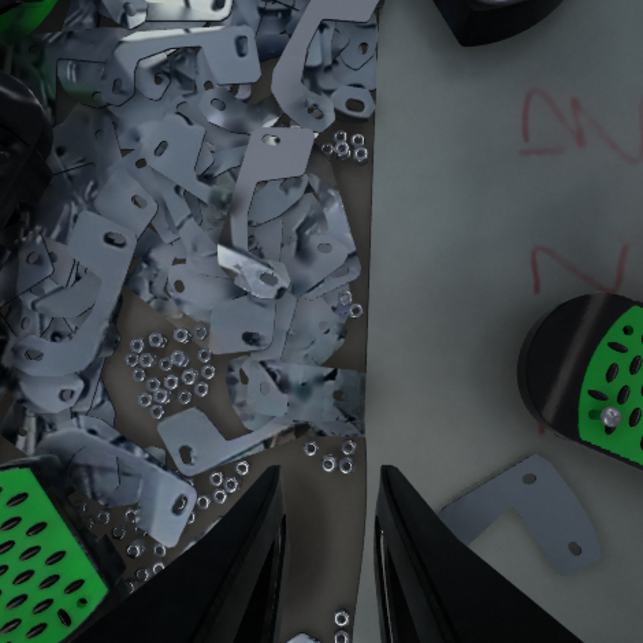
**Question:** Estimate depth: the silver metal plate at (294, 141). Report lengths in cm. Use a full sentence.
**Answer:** From the look of it, the silver metal plate at (294, 141) is 18.9 centimeters from the camera.

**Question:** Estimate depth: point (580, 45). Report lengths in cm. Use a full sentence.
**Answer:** From the look of it, point (580, 45) is 19.5 centimeters from the camera.

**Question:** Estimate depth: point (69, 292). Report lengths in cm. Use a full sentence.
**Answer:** From the look of it, point (69, 292) is 19.7 centimeters from the camera.

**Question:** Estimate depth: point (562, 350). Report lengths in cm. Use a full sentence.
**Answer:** From the look of it, point (562, 350) is 15.3 centimeters from the camera.

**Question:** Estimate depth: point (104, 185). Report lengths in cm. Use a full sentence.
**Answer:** From the look of it, point (104, 185) is 20.8 centimeters from the camera.

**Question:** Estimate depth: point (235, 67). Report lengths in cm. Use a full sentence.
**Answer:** From the look of it, point (235, 67) is 20.6 centimeters from the camera.

